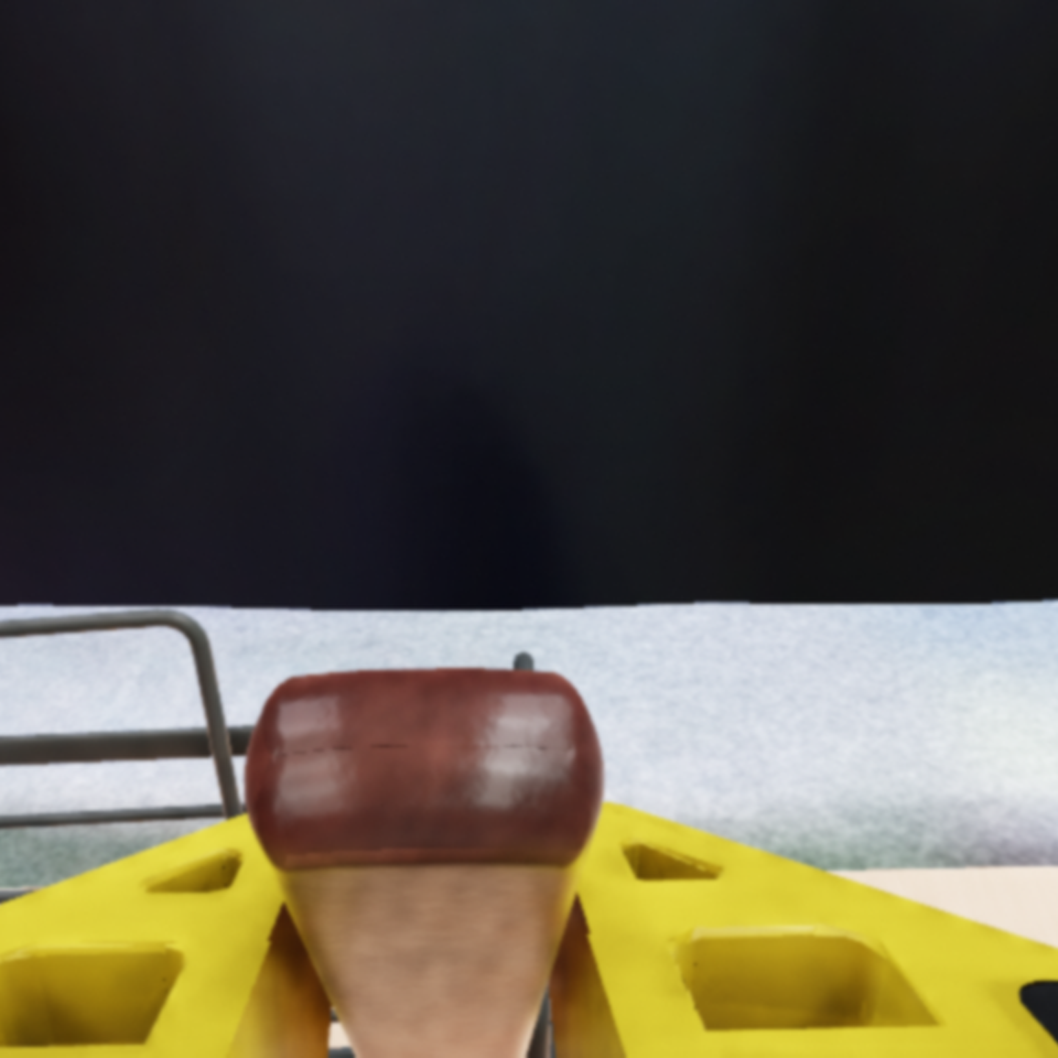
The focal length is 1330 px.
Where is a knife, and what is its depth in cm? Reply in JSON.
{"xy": [426, 893], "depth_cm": 6.1}
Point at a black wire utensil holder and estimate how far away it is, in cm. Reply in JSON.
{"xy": [168, 741], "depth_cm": 20.8}
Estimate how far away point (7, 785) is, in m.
1.338
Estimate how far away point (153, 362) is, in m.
1.174
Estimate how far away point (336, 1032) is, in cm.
31.6
